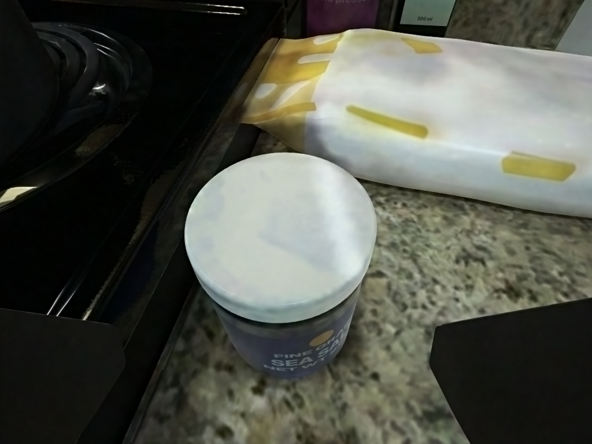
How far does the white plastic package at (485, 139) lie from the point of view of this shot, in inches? About 7.2in from the camera.
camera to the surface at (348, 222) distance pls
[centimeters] The camera is 10.9cm from the surface at (348, 222).
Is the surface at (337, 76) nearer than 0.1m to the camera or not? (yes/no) No.
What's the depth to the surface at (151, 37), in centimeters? 26.3cm.
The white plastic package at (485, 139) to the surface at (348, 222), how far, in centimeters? Looks like 12.4cm.
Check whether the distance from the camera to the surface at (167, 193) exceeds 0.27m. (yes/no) No.
